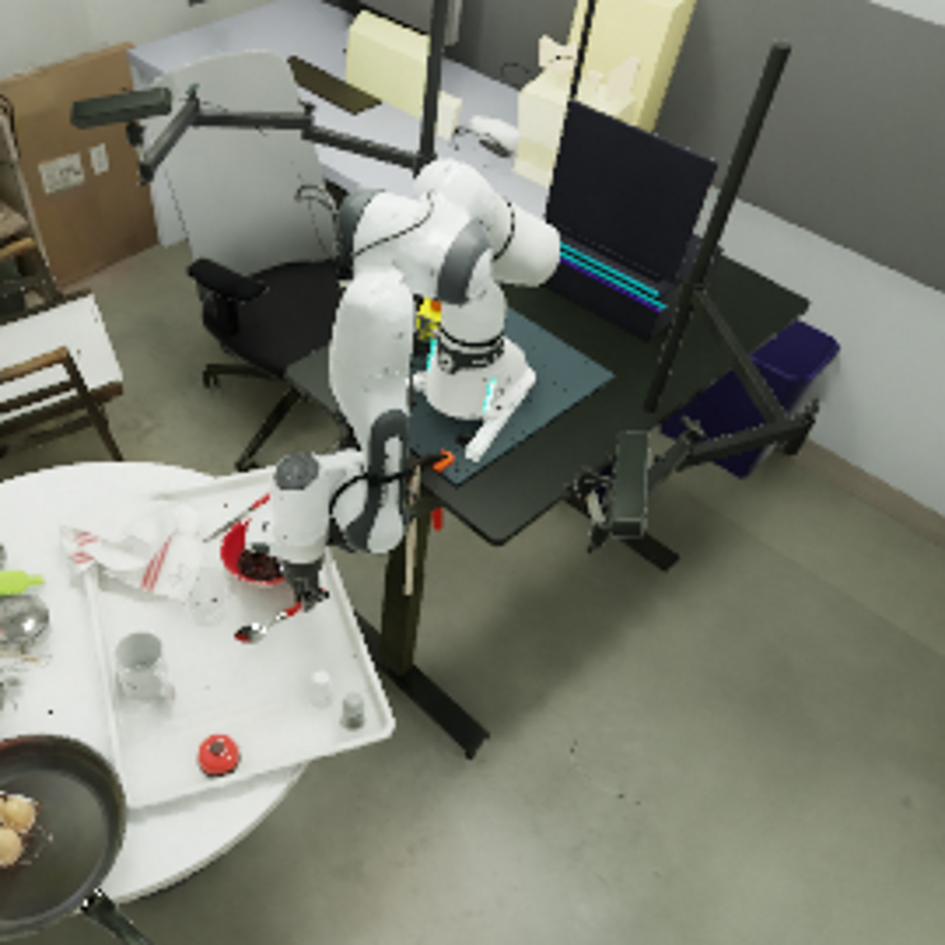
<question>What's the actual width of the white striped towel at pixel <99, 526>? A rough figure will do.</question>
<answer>Probably around 0.2m.</answer>
